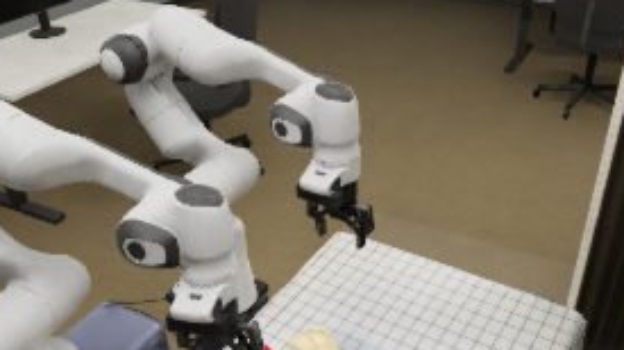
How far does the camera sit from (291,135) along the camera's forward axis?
3.969 ft

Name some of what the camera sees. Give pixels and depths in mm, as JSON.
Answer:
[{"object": "tan snack bag", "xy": [318, 342], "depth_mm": 1484}, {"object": "clear blue plastic bottle", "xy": [361, 342], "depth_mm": 1448}]

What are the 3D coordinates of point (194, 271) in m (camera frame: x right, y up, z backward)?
(-0.177, -0.146, -0.973)

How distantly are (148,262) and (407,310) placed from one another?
835mm

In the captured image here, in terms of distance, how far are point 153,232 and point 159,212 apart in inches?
1.24

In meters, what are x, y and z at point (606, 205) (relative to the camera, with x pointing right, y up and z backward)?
(0.830, -0.087, -1.815)

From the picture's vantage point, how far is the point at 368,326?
1.571 meters

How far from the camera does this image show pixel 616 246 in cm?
181.2

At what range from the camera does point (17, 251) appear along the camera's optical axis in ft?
3.645

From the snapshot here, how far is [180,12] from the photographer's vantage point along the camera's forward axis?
1.308 meters

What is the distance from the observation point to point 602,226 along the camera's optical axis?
1.847 m

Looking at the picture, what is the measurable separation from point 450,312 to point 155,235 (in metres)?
0.907

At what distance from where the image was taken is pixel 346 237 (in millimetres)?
1897

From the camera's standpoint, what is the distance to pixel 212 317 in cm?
95.4
